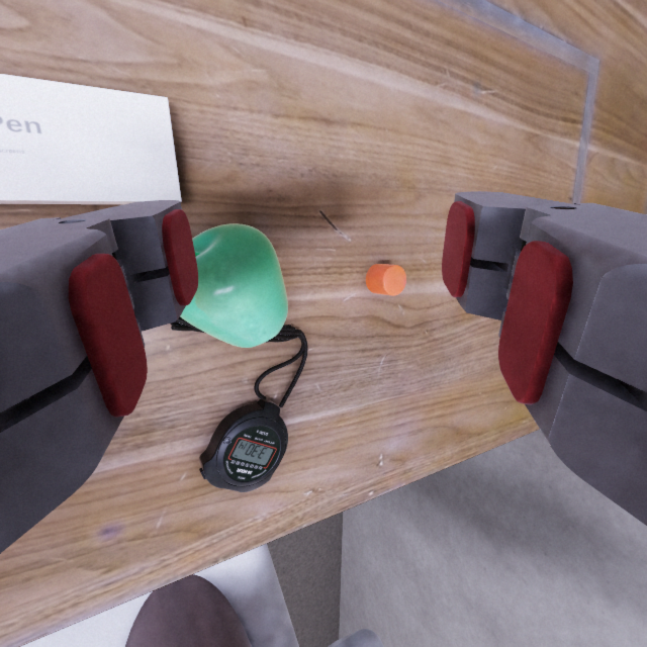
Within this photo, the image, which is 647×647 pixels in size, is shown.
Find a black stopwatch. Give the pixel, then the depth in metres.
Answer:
(240,446), 0.259 metres

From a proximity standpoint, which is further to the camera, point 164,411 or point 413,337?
point 413,337

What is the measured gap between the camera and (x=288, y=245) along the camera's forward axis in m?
0.272

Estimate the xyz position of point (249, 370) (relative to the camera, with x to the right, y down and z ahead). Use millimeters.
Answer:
(-58, 37, 274)

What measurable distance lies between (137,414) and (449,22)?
414 mm

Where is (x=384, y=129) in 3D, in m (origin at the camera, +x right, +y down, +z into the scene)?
(0.052, -0.164, 0.298)

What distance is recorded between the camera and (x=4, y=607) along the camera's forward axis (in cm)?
21.9

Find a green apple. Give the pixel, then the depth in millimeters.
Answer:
(236,280), 186 millimeters

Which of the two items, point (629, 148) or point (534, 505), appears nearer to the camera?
point (629, 148)

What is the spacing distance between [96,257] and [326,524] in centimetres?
167.8

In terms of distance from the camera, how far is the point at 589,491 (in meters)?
0.686

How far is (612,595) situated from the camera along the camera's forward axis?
0.667 m

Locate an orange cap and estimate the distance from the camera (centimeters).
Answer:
(387,282), 29.6 centimeters

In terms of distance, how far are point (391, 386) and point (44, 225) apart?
31.5cm

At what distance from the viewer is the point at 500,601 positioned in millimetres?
878

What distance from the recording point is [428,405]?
0.386 metres

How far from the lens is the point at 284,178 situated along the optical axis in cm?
26.2

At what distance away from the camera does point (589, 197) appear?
1.571 ft

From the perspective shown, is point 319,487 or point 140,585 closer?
point 140,585

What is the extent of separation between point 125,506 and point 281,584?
4.977 feet
